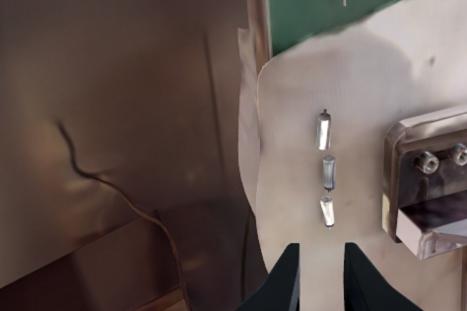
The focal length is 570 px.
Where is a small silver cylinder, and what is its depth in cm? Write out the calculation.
Pixel: (322, 119)
Opposite edges: (322, 149), (325, 109)
Size in pixels = √((325 - 322)² + (149 - 109)²) = 40 px
Actual size ≈ 1.6 cm
Depth = focal length × actual size / size in pixels = 570 × 1.6 / 40 = 22.8 cm
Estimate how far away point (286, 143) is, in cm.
22.5
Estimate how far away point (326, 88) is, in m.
0.219
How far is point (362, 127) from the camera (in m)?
0.236
